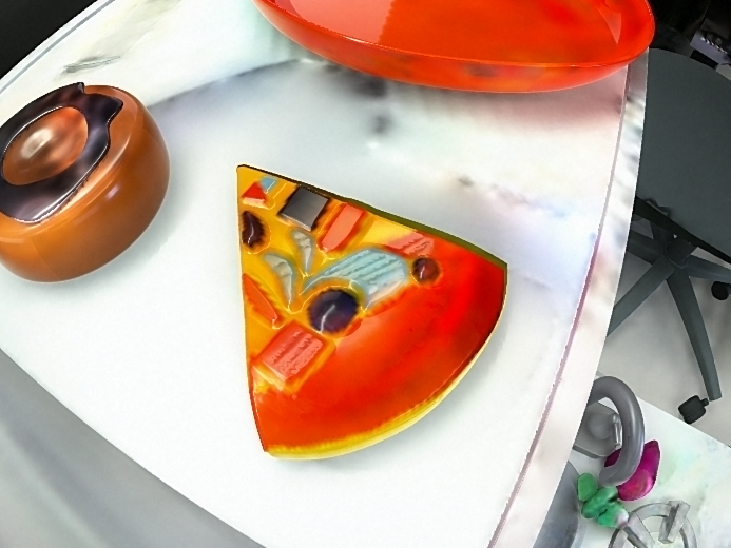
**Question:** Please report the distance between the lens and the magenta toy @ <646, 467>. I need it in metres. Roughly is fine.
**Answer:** 0.40 m.

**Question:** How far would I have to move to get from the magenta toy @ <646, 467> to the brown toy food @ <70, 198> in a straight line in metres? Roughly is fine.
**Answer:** 0.52 m.

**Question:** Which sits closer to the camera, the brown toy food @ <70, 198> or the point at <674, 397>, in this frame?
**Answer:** The brown toy food @ <70, 198>.

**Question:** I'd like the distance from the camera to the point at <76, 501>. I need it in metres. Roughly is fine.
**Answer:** 0.09 m.

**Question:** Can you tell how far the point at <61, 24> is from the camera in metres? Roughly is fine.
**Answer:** 0.41 m.

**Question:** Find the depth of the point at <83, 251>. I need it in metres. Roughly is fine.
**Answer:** 0.10 m.

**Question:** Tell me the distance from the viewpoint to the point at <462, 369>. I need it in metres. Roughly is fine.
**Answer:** 0.09 m.

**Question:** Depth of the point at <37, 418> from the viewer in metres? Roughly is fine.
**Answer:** 0.12 m.

